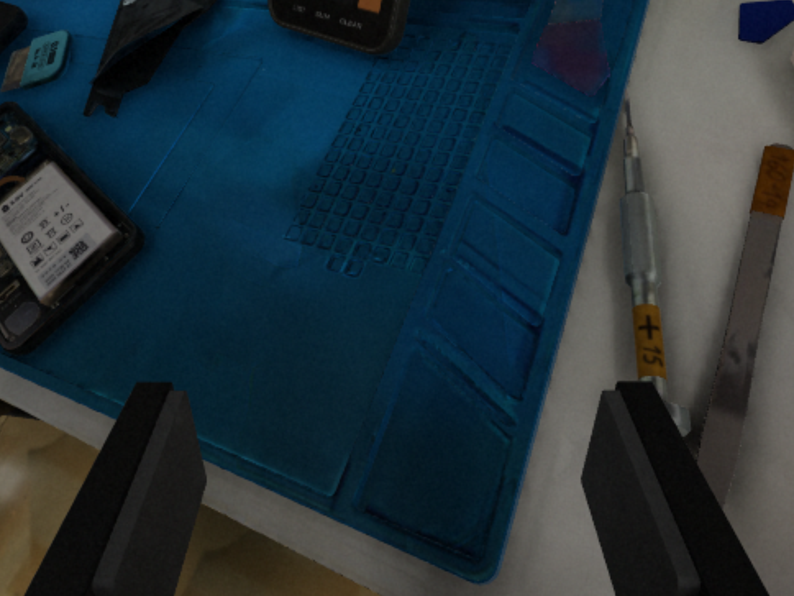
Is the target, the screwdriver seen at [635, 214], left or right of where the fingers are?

My answer: right.

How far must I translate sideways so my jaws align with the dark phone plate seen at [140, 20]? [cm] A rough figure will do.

14 centimetres left.

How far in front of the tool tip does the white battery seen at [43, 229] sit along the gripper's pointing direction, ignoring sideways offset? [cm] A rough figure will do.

15 centimetres.

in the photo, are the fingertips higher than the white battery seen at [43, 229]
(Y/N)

N.

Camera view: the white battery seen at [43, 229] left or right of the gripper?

I'd say left.

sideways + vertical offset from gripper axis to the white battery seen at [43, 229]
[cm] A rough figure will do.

Move the gripper 15 centimetres left and 4 centimetres down.

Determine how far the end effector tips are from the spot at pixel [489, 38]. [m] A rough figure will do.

About 0.21 metres from the spot at pixel [489, 38].

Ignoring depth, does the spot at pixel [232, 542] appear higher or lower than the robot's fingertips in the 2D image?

The spot at pixel [232, 542] is lower in the 2D image.

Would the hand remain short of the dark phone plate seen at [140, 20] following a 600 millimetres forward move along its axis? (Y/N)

N

